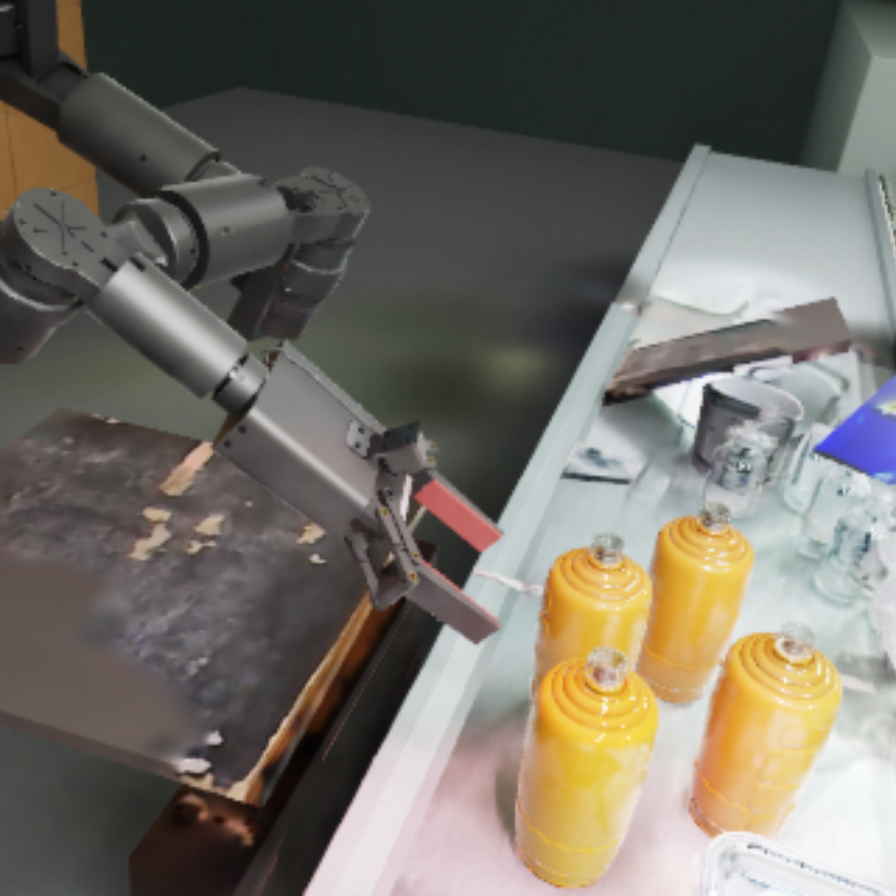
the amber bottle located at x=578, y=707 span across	0.085 meters
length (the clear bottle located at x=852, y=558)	0.125 meters
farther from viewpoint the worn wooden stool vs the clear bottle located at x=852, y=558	the worn wooden stool
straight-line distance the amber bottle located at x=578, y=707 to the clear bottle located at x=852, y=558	0.512 meters
